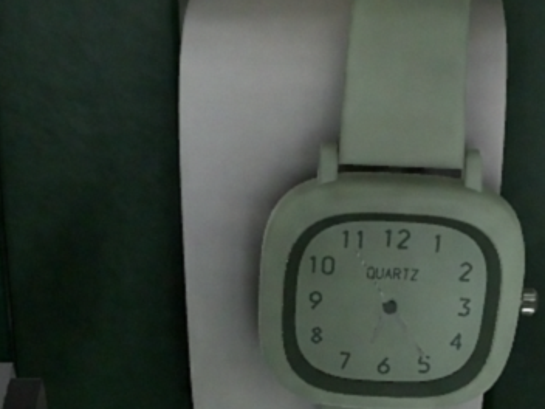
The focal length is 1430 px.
Q1. Camera distance of pixel <64, 5>? A rough figure will do.
A1. 20 centimeters.

Q2. What depth would a depth sensor at the camera report for the pale green watch at pixel <438, 302>? A rough figure will do.
A2. 19 centimeters.

Q3. Give me the depth of pixel <146, 233>. A rough figure will do.
A3. 21 centimeters.

